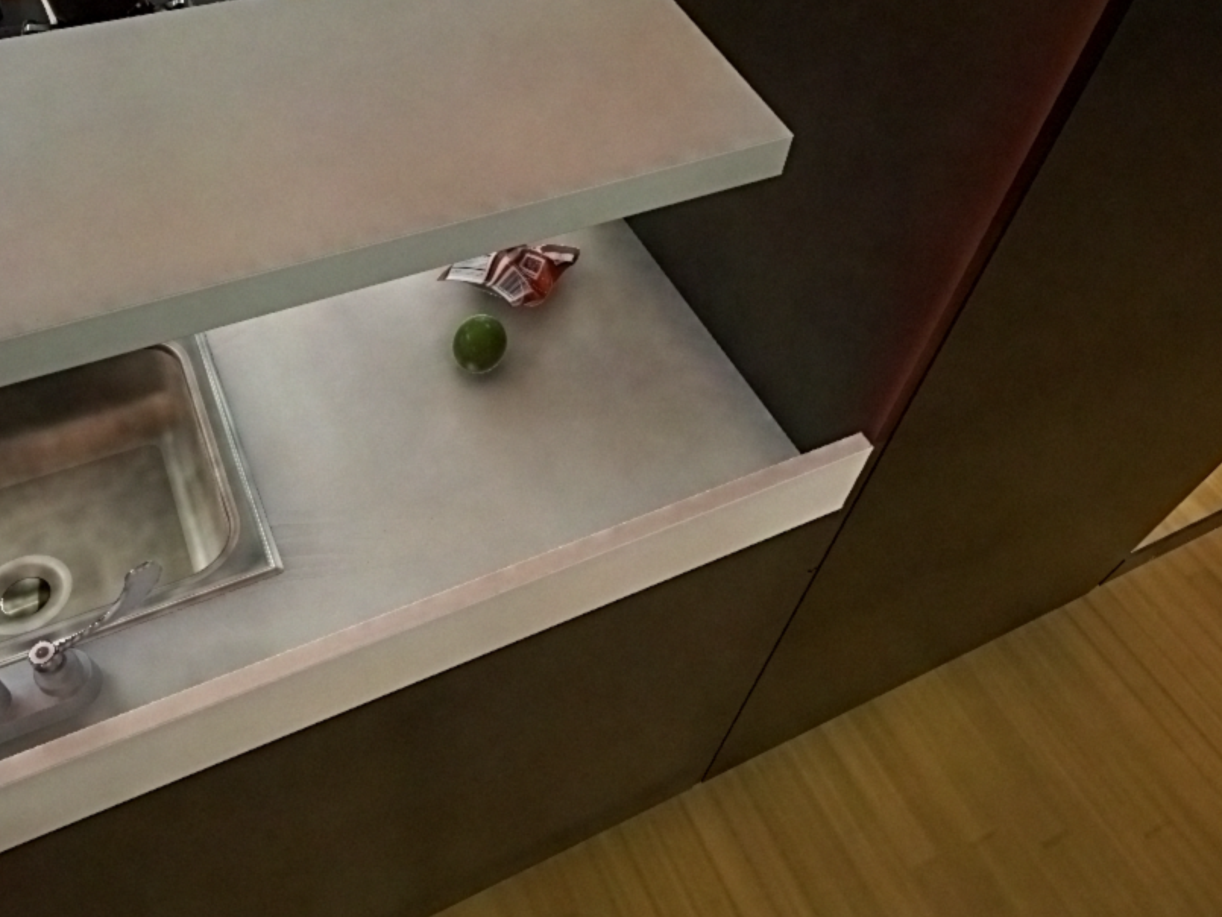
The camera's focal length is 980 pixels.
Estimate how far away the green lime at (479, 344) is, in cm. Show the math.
Actual span ≈ 6.3 cm
Opposite edges: (479, 314), (479, 373)
Span in the image = 373 - 314 = 59 px
Distance = focal length · actual span / span in the image = 980 · 6.3 / 59 = 104.6 cm
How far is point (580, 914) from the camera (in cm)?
149.3
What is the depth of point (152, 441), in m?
1.108
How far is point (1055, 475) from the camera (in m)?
1.215
